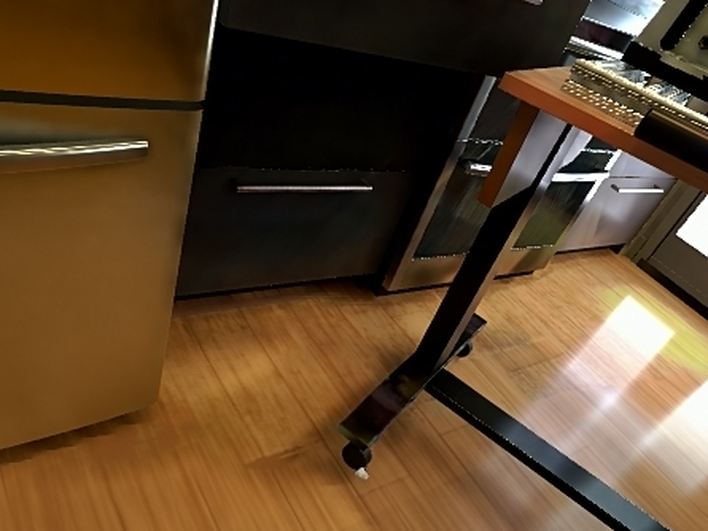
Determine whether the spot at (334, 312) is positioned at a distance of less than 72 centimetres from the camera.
No

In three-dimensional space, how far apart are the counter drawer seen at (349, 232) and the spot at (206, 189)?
41.4 centimetres

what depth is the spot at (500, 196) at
81.4 centimetres

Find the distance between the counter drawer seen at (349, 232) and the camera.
140.5 centimetres

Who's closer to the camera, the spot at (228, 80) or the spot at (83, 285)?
The spot at (83, 285)

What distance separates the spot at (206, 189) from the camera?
110.2 centimetres

